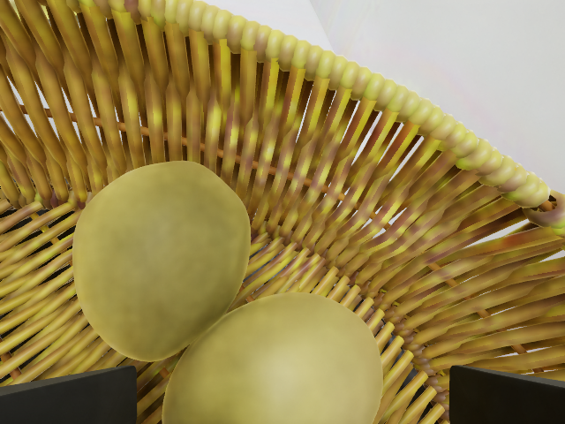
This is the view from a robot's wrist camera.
the surface at [289, 409] depth from viewpoint:
7.0 cm.
farther from viewpoint the surface at [406, 292] vs the surface at [63, 58]:
The surface at [406, 292].
camera depth of the surface at [1, 352]:
9.7 cm.
the surface at [499, 349] camera range:
10.8 cm.
the surface at [297, 234] z-depth:
13.0 cm.
